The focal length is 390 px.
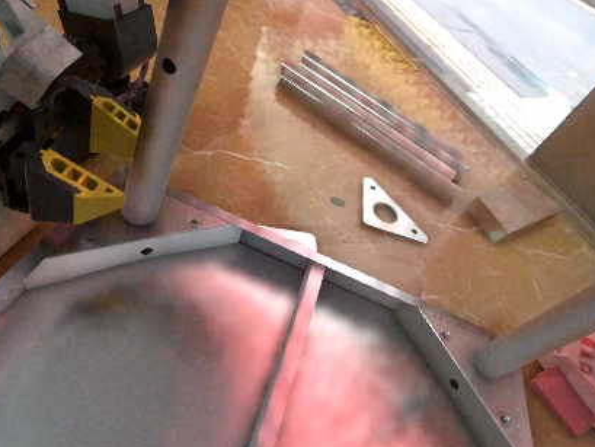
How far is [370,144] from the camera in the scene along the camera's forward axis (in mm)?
673

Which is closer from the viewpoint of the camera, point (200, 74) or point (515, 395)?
point (200, 74)

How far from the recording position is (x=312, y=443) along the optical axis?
13.08 inches

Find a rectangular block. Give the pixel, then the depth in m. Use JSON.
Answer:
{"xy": [517, 210], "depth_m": 0.638}

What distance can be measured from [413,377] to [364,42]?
34.24 inches

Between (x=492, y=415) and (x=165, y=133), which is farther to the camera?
(x=492, y=415)

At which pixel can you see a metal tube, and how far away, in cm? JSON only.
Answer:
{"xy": [419, 173], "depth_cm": 64.8}

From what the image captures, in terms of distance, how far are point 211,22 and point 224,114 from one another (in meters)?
0.391

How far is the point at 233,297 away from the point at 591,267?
64.4cm

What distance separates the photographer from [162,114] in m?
0.287

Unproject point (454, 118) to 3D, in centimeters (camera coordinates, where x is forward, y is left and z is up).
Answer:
(88.2, -36.1, 24.0)

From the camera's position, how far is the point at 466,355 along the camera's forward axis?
40.8 cm

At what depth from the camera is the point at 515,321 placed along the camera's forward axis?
1.712 ft

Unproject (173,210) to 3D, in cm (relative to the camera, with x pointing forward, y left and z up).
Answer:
(40.8, 12.9, 1.3)

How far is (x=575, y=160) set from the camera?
2.522 feet

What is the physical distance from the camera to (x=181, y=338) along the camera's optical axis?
35.3cm

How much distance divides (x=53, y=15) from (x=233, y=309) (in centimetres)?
60.6

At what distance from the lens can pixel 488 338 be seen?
0.433 m

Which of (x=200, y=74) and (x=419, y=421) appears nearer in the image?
(x=200, y=74)
